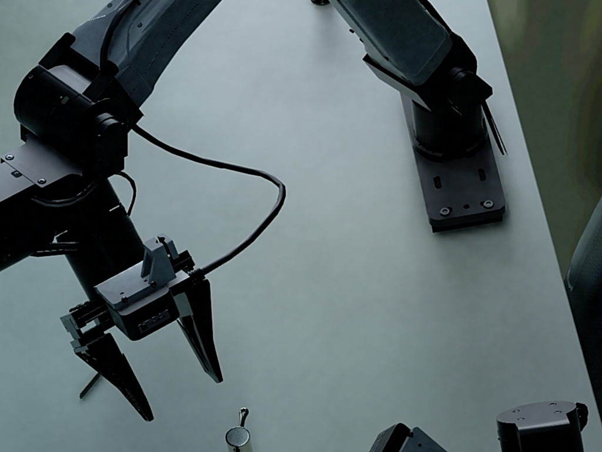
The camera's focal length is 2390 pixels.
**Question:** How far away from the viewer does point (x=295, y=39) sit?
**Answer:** 232 cm

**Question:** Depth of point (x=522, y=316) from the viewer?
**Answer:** 206 cm

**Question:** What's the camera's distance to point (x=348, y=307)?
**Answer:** 209 cm

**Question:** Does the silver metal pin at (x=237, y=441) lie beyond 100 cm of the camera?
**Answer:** Yes

